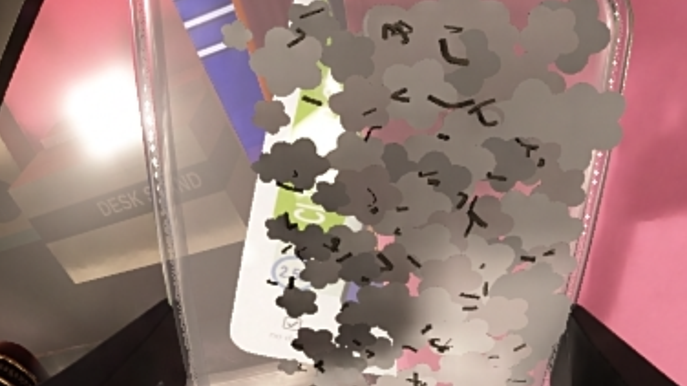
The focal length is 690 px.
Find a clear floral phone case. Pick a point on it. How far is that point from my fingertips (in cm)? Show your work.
Where the fingertips would meet: pixel (368, 333), depth ≈ 11.3 cm
Clear floral phone case: pixel (457, 160), depth ≈ 9.1 cm
Ahead = object depth - fingertip depth = 9.1 - 11.3 = -2.2 cm
Right of the fingertips ≈ 1.2 cm
Down from the fingertips ≈ -3.1 cm
Distance = √(ahead² + right² + down²) = √((-2.2)² + 1.2² + (-3.1)²) = 4.0 cm
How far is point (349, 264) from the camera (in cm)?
10.0
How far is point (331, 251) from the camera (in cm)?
9.8
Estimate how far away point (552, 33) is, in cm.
8.3
